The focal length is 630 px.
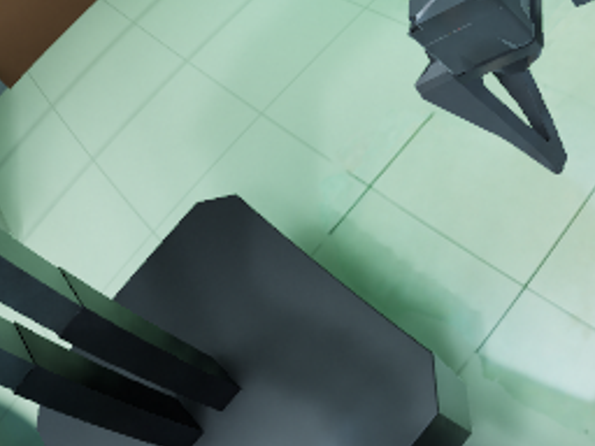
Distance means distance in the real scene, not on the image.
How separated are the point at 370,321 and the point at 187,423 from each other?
32.4 cm

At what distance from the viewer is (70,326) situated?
2.287ft

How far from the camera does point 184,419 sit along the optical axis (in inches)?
37.28

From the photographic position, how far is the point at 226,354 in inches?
39.77

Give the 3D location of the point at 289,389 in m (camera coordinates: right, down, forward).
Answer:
(-0.020, 0.248, 0.934)

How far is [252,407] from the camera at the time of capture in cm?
94.7

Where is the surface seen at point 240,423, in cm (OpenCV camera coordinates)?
(-9.7, 30.6, 94.3)

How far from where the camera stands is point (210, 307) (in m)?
1.07

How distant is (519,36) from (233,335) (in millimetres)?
929

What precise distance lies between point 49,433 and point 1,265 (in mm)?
626

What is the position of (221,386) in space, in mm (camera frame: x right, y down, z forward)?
(-120, 245, 935)

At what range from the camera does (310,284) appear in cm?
100.1

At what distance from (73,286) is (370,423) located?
43.1 cm

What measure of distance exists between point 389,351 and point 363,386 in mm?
63

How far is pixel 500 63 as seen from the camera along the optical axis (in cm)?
14.3

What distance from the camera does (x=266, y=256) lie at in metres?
1.06

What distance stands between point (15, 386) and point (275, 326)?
430 mm

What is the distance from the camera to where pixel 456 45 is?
141mm
